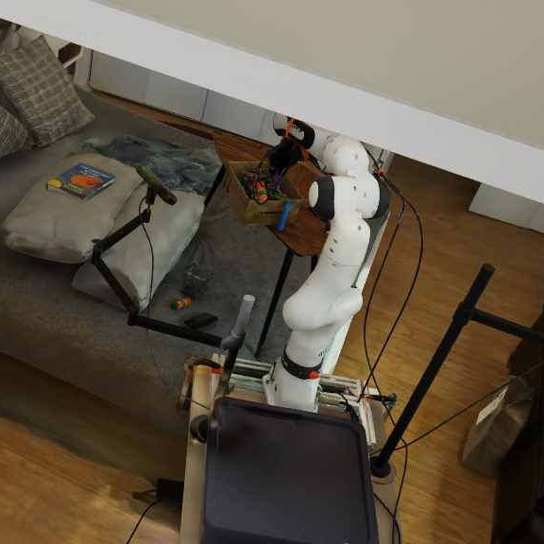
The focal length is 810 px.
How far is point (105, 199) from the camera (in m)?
3.09
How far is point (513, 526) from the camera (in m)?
2.96
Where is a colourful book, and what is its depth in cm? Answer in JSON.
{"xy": [75, 185], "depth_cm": 311.5}
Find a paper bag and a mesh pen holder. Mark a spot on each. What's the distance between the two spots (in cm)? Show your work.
Paper bag: at (499, 418), depth ~ 322.8 cm
Mesh pen holder: at (195, 293), depth ~ 316.0 cm
Gap across the image ~ 132.2 cm
Depth gap = 322.8 - 316.0 = 6.8 cm
Total distance = sqrt(gap across the image**2 + depth gap**2) = sqrt(132.2**2 + 6.8**2) = 132.4 cm
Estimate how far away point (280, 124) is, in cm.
239.2
